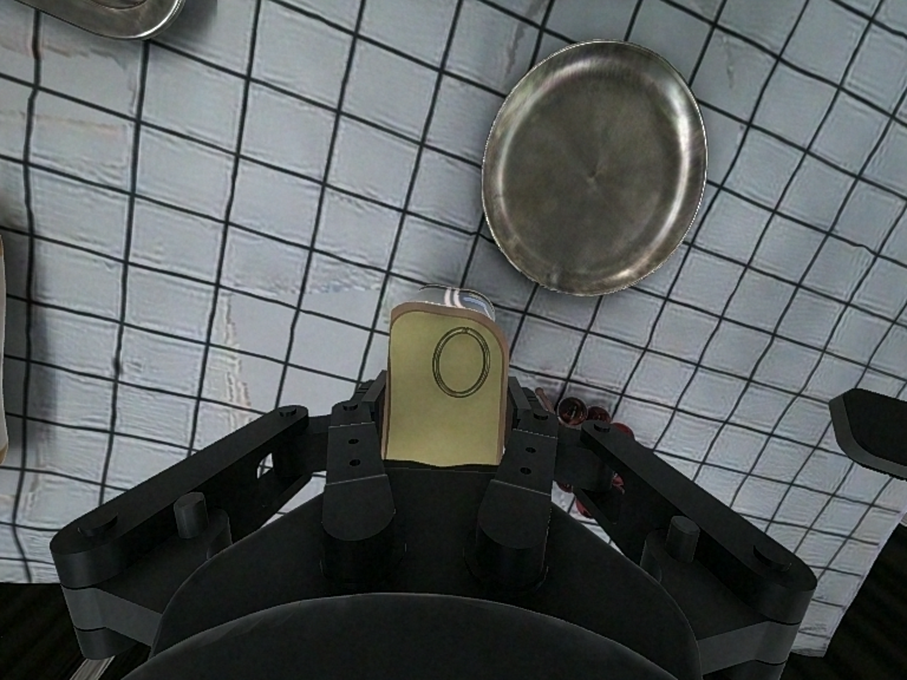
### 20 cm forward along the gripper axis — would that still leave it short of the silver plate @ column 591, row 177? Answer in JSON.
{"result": false}

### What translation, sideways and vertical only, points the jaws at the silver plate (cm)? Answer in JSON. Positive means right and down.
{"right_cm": 8.6, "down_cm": -10.9}

